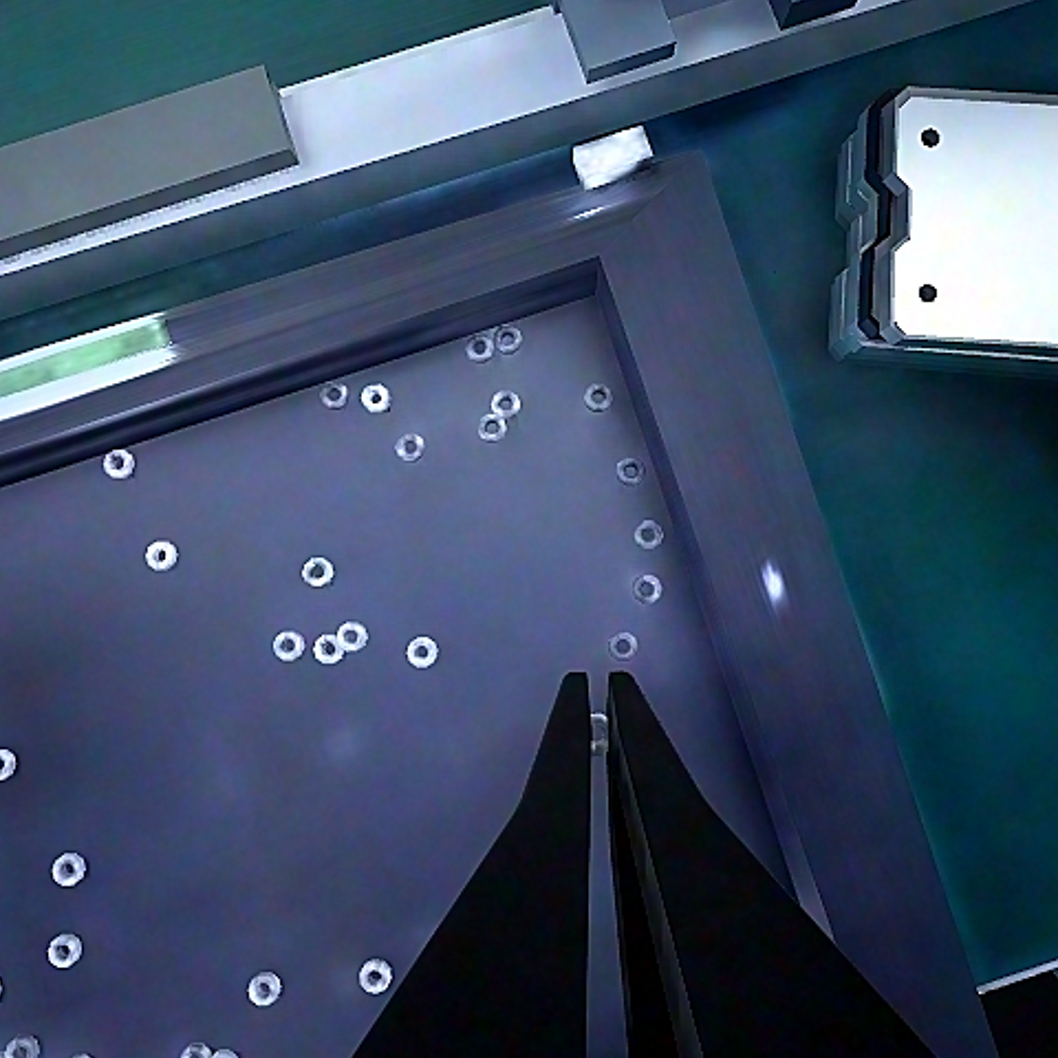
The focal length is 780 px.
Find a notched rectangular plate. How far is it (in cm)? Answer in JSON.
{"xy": [876, 139], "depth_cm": 15.9}
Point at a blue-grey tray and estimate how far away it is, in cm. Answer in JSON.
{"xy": [157, 726], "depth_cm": 16.9}
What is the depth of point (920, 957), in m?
0.155
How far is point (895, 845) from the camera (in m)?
0.158
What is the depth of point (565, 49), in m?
0.171
